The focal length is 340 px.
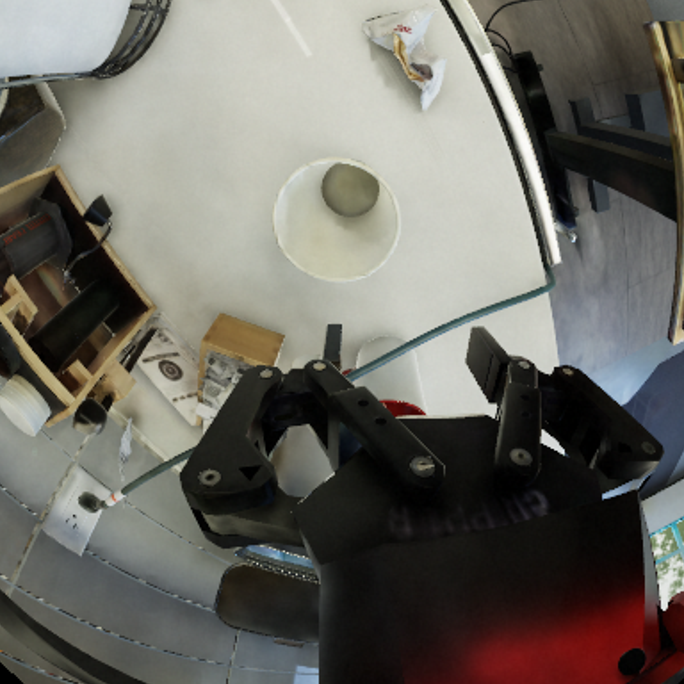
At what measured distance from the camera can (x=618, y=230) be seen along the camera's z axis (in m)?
1.036

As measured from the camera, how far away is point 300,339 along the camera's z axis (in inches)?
16.92

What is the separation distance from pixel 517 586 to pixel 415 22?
314mm

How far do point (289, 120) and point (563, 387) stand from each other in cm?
30.8

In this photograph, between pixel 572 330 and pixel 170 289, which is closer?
pixel 170 289

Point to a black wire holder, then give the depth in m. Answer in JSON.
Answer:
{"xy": [97, 72], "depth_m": 0.207}

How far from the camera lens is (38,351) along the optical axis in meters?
0.291

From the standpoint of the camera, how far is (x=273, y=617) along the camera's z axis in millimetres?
392

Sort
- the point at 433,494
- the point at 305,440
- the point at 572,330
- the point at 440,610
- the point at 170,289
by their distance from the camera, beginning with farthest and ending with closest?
1. the point at 572,330
2. the point at 305,440
3. the point at 170,289
4. the point at 433,494
5. the point at 440,610

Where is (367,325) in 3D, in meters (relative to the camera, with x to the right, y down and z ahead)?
(0.031, -0.020, 0.406)

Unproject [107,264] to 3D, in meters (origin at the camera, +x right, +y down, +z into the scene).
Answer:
(-0.317, -0.097, 0.375)

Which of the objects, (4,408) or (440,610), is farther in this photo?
(4,408)

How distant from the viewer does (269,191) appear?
0.316 meters

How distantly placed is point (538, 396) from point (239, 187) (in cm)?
32.9

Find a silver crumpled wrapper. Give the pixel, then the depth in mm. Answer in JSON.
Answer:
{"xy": [403, 40], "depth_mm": 187}

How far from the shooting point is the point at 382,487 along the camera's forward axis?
2.97 inches

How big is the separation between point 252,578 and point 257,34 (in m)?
0.674

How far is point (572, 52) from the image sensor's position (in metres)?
0.663

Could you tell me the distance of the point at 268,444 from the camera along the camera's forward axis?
0.377 ft
